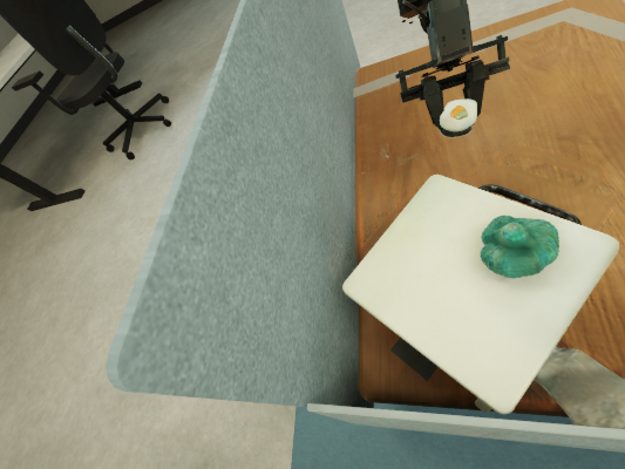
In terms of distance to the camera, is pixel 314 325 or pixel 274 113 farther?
pixel 314 325

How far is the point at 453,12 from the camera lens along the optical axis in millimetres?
265

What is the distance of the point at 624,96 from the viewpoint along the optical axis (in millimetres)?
389

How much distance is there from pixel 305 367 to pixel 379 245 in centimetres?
13.1

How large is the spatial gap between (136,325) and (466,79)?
0.34m

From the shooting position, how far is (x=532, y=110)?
0.43 metres

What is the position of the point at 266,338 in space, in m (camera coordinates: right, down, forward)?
(-0.030, 0.067, 0.200)

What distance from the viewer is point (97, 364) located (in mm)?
1440

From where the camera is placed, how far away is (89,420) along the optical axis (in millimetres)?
1304

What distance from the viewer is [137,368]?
115 mm

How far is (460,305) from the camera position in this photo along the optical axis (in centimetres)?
24.9

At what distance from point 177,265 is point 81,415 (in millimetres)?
1705

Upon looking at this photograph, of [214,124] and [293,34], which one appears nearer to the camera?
[214,124]

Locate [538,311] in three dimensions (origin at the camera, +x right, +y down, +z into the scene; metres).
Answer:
(0.165, 0.056, 0.228)

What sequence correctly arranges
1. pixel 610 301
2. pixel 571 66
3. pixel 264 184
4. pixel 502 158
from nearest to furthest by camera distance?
pixel 264 184
pixel 610 301
pixel 502 158
pixel 571 66

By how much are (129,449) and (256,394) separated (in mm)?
1391

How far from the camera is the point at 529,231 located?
228 mm
